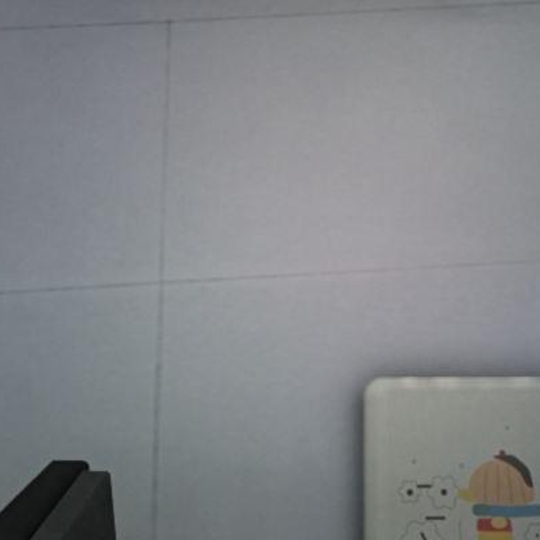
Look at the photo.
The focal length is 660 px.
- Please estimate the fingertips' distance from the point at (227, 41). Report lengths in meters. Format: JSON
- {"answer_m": 0.173}
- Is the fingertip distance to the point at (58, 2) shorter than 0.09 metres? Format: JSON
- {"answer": false}
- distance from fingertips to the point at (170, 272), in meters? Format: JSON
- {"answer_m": 0.126}
